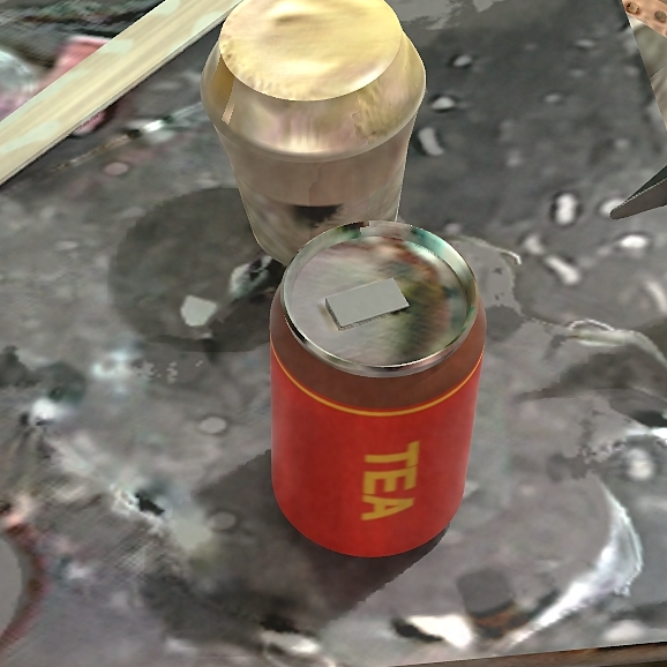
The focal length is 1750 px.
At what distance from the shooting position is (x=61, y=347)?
633 mm

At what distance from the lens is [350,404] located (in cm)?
50.8

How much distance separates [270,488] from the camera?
0.596 meters

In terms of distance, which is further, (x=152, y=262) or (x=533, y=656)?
(x=152, y=262)

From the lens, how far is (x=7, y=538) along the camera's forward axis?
581mm

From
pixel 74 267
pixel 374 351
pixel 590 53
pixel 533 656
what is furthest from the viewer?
pixel 590 53

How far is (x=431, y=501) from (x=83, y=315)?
0.531 feet

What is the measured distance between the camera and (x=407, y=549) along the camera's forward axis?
1.876ft

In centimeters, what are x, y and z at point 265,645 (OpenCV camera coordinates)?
(-2.2, 10.0, 55.8)

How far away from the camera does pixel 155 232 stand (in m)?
0.669

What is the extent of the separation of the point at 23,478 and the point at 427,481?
14.5cm

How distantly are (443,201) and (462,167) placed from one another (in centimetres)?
2.0

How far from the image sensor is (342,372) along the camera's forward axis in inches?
19.85

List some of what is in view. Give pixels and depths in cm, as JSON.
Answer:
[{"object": "long wooden stick", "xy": [7, 147], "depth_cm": 69.0}, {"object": "beige container", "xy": [295, 151], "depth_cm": 58.6}, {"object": "red can", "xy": [350, 313], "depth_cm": 51.6}]

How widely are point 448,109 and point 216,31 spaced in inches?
4.21

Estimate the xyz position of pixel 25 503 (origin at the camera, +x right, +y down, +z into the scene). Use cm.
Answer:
(-10.4, 5.7, 59.0)

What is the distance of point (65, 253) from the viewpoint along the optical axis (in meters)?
0.661

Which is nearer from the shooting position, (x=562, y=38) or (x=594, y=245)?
(x=594, y=245)
